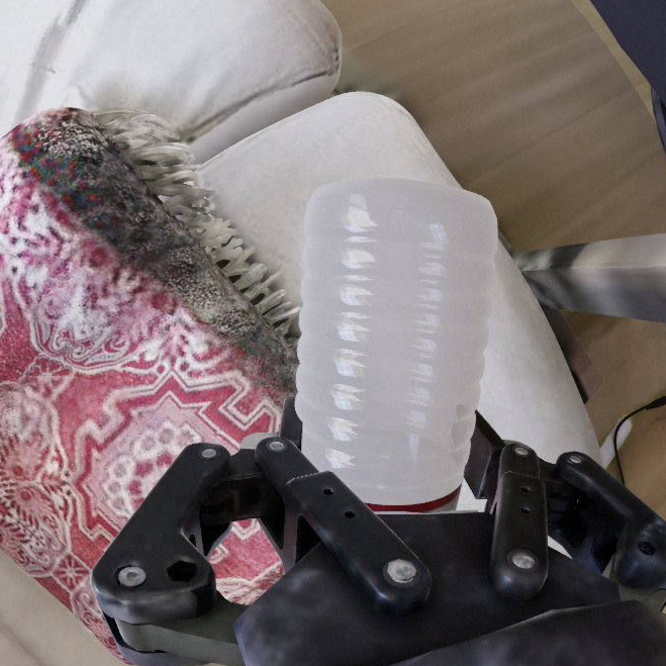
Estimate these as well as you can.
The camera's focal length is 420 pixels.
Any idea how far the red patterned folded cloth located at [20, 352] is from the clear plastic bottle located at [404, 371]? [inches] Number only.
10.5
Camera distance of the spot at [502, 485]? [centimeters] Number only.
9.7
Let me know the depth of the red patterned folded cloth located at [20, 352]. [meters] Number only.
0.239
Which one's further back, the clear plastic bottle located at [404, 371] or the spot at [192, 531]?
clear plastic bottle located at [404, 371]
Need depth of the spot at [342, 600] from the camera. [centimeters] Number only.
6.5
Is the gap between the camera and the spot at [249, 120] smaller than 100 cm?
yes
